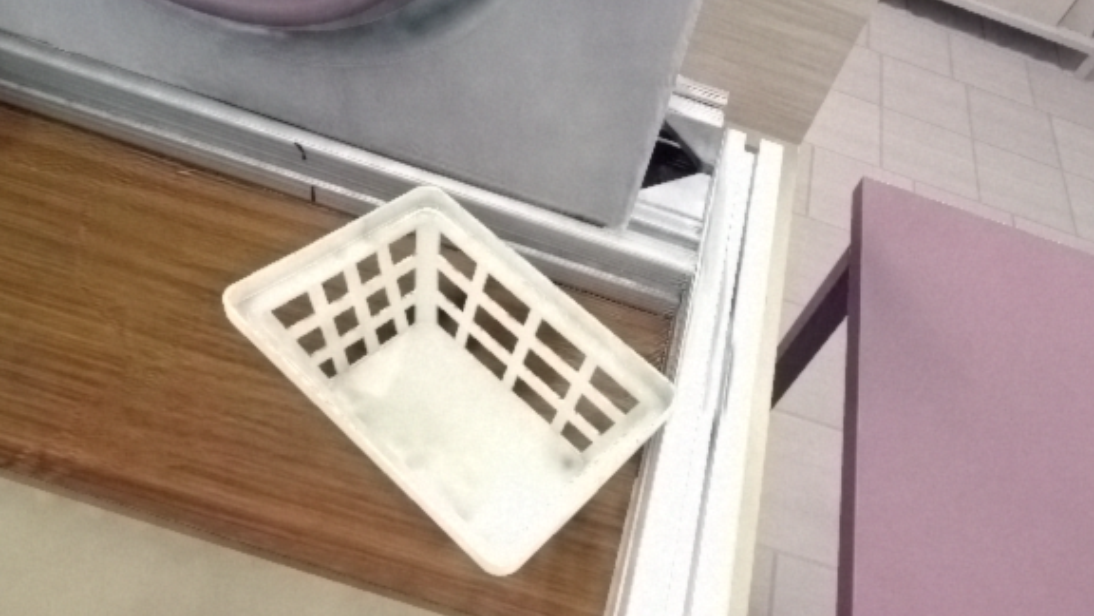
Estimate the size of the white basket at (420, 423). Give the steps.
True span ≈ 15.1 cm
Opposite edges: (330, 234), (594, 492)
Span in the image = √((594 - 330)² + (492 - 234)²) = 369 px
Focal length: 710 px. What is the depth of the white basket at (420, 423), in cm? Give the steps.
Distance = focal length · true span / span in the image = 710 · 15.1 / 369 = 29.1 cm
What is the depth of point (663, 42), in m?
0.272
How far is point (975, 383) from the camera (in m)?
0.596
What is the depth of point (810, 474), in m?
1.398
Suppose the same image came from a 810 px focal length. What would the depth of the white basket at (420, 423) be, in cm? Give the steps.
Distance = focal length · true span / span in the image = 810 · 15.1 / 369 = 33.1 cm
